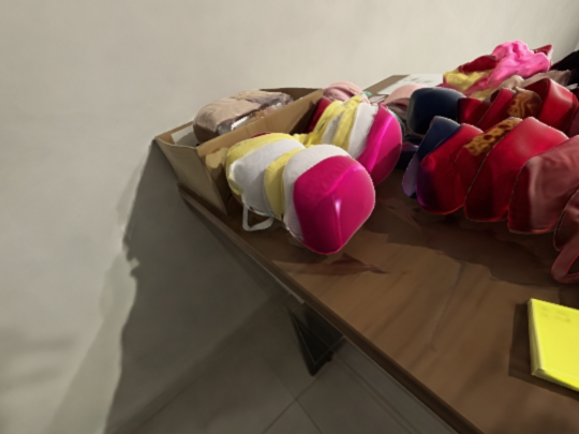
(1) whats closer to the camera the spot at pixel (x=566, y=267) or the bright pink underwear near (x=510, y=66)
Solution: the spot at pixel (x=566, y=267)
(2) Distance of the magenta bra near (x=342, y=205) from the lens? No need to be exact.
Solution: approx. 0.32 m
(3) I need the actual distance from the magenta bra near (x=342, y=205) to the bright pink underwear near (x=510, y=66), not the on-screen one. No need to be exact.
Solution: approx. 0.47 m
(4) Which object lies further away from the lens, the spot at pixel (x=373, y=200) or the spot at pixel (x=264, y=227)?
Solution: the spot at pixel (x=264, y=227)
(5) Depth estimate for the spot at pixel (x=314, y=124), please. No need to be exact.
Solution: approx. 0.48 m
(6) what depth is the spot at pixel (x=238, y=98) at
No need to be exact.
Solution: approx. 0.54 m
